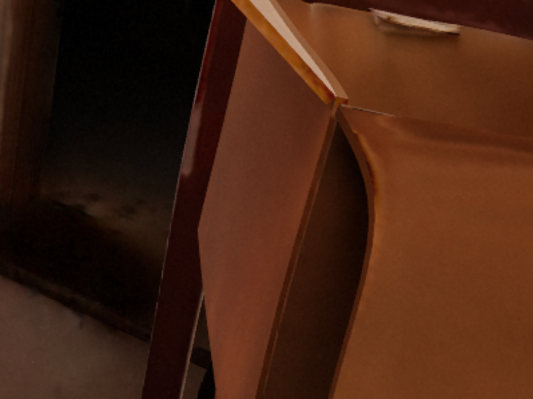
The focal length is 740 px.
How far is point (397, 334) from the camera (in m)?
0.15
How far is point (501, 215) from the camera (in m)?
0.16
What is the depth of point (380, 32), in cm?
41.3
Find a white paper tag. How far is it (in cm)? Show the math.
Pixel: (405, 19)
Edges: (376, 14), (462, 32)
Size in the image = √((462 − 376)² + (32 − 14)²) = 88 px
Physical size ≈ 5.1 cm
Depth = focal length × physical size ÷ size in the image = 740 × 5.1 ÷ 88 = 42.9 cm
